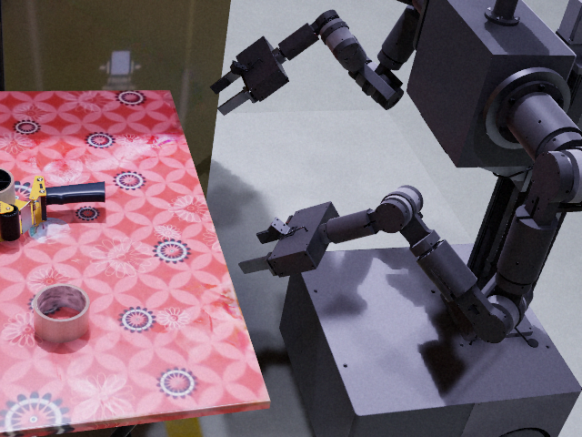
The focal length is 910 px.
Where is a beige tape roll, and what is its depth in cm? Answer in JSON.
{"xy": [55, 296], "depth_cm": 148.8}
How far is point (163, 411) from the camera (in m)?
1.370
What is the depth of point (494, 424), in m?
2.141
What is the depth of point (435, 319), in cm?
226.5
